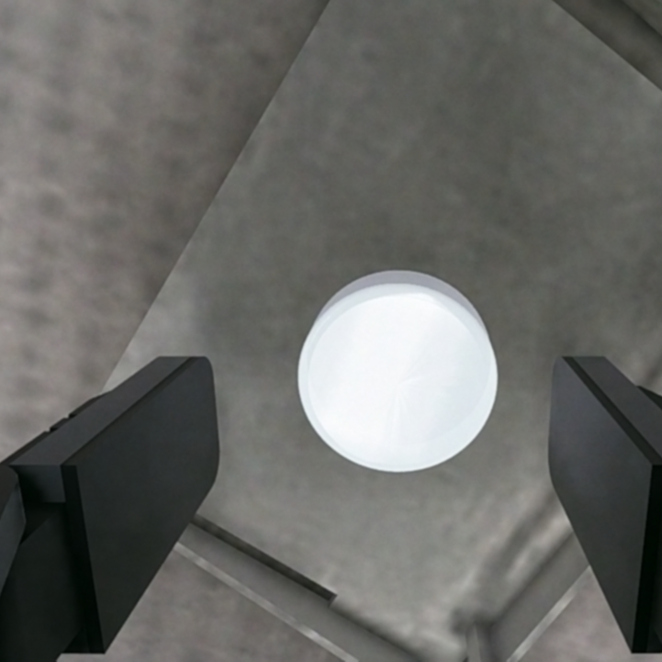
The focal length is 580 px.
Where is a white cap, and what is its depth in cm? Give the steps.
Location: (385, 381)
Edge pixels: (364, 277), (427, 467)
Size in the image = √((427 - 364)² + (467 - 277)²) = 200 px
Real size ≈ 3.8 cm
Distance = focal length × real size / size in the image = 580 × 3.8 / 200 = 11.0 cm
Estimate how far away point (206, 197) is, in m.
0.112
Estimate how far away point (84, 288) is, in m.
0.116
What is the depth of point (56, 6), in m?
0.104
